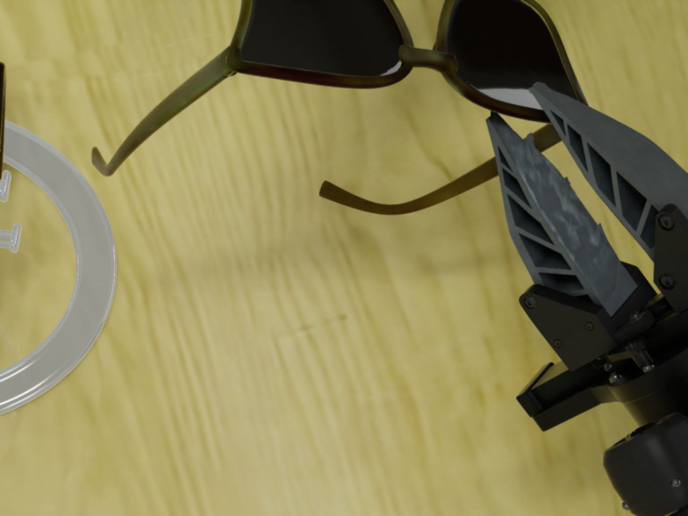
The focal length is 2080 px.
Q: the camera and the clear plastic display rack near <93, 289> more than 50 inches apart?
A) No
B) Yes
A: A
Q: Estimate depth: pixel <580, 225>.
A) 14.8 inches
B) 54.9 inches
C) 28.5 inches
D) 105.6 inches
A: C
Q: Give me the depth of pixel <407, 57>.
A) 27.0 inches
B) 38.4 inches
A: A
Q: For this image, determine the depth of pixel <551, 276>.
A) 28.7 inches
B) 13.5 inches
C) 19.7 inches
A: A
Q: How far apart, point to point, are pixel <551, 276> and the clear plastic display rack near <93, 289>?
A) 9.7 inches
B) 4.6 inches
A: A
